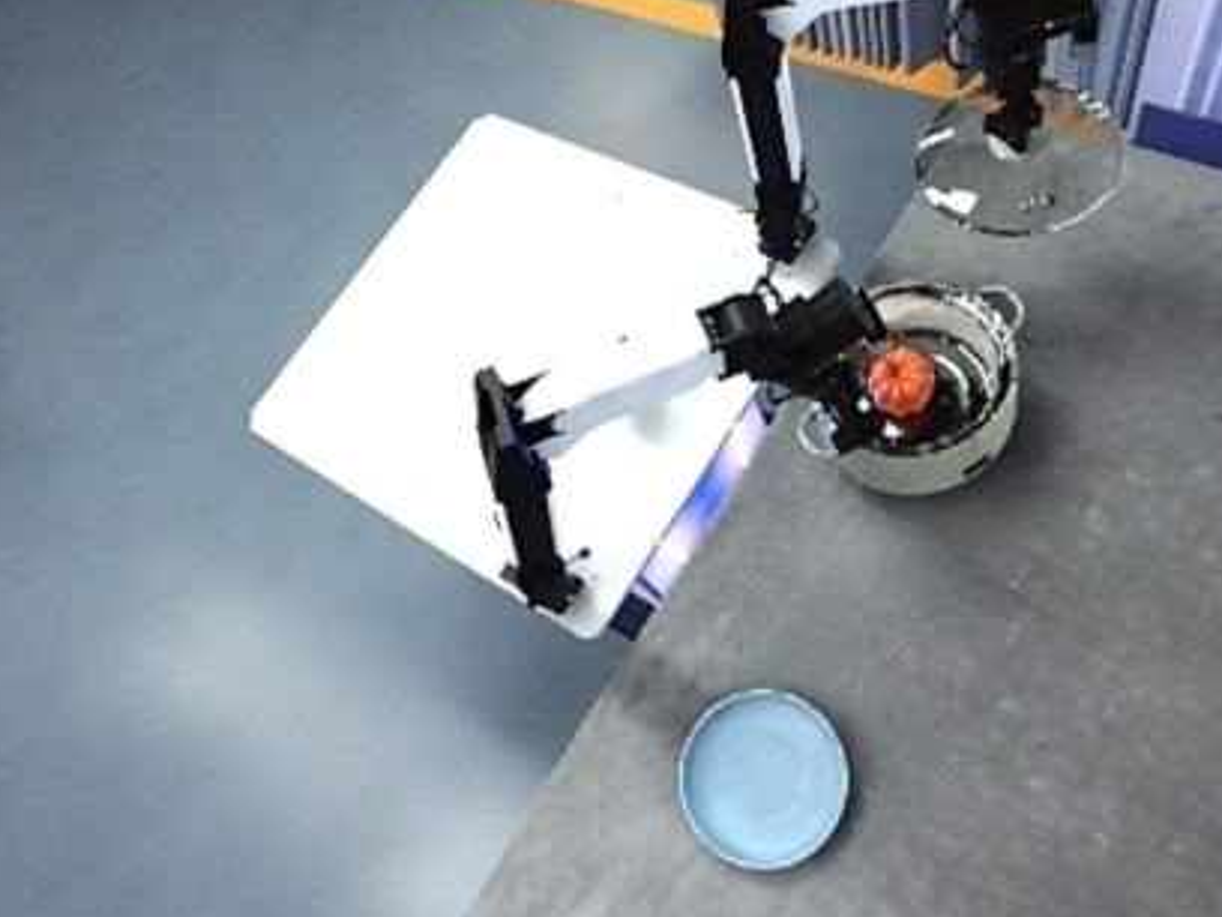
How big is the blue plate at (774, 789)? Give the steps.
Actual size ≈ 19.9 cm
Opposite edges: (763, 689), (763, 868)
Apparent size = 868 - 689 = 179 px
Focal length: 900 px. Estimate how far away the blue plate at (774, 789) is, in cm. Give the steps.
Distance from the camera = focal length · actual size / apparent size = 900 · 19.9 / 179 = 100.1 cm
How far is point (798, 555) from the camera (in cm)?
116.0
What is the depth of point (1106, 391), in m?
1.135
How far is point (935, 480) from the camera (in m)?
1.082
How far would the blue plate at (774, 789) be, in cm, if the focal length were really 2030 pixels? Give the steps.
Distance from the camera = focal length · actual size / apparent size = 2030 · 19.9 / 179 = 225.7 cm
